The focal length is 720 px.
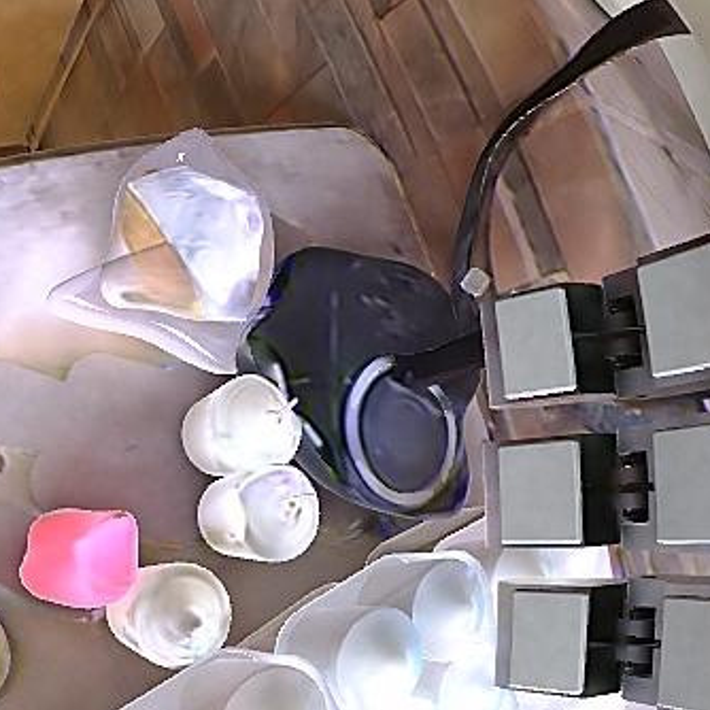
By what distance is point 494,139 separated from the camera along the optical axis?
0.350 m

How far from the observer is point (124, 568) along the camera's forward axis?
23.4cm

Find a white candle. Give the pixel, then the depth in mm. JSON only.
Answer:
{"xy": [224, 419], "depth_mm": 266}

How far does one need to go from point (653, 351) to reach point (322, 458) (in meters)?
0.161

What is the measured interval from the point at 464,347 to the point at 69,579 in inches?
6.88

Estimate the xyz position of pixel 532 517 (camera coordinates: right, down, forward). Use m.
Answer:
(0.047, 0.041, 0.181)

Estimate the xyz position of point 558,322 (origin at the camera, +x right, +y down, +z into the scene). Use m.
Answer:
(0.052, -0.009, 0.179)

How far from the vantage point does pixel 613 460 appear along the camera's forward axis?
0.593ft

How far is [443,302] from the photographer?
1.176 ft

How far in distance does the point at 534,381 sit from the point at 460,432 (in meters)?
0.169

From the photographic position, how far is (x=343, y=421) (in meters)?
0.297

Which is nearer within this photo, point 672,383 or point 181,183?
point 672,383

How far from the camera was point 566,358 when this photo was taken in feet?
0.579

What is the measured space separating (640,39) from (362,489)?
22.5 cm

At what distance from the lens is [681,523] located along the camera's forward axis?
15.2 cm

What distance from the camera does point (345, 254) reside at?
329mm

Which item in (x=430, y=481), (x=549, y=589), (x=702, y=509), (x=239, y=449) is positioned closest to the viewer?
(x=702, y=509)

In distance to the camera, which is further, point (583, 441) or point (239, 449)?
point (239, 449)
